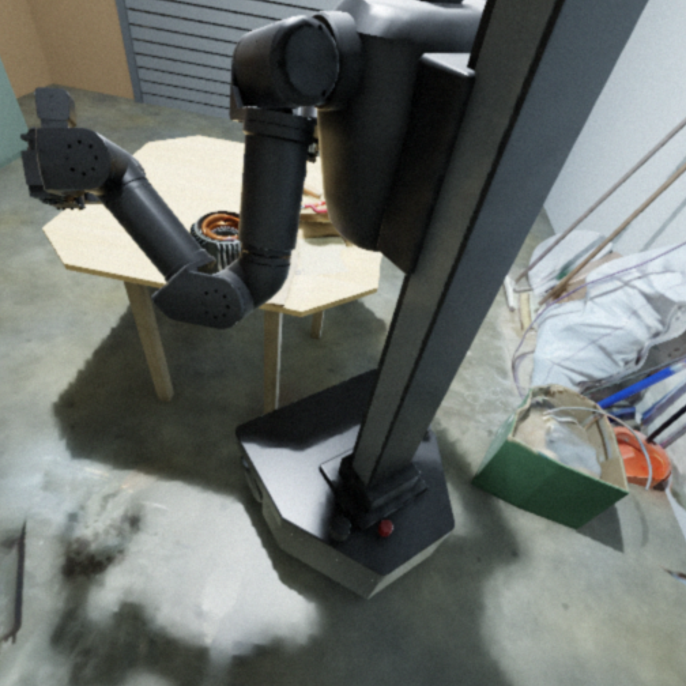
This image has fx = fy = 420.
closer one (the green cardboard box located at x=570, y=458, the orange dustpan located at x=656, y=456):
the green cardboard box
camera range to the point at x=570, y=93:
0.50 metres
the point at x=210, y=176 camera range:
1.44 metres
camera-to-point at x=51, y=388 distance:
1.62 metres
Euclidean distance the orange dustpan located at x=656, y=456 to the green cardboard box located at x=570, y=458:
0.59 metres
